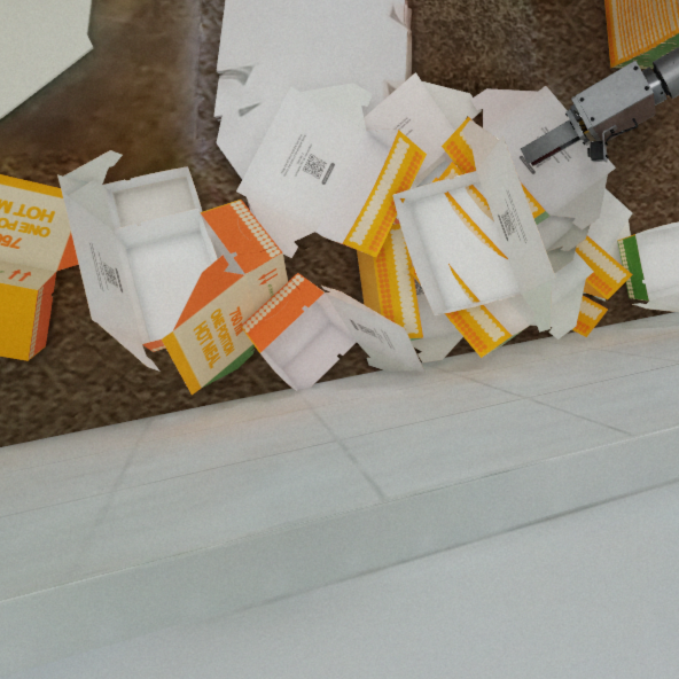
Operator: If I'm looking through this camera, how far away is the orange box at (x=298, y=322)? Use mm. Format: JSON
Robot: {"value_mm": 1018}
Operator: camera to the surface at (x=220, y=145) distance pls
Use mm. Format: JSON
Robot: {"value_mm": 1009}
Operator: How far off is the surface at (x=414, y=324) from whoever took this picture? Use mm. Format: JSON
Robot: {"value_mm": 971}
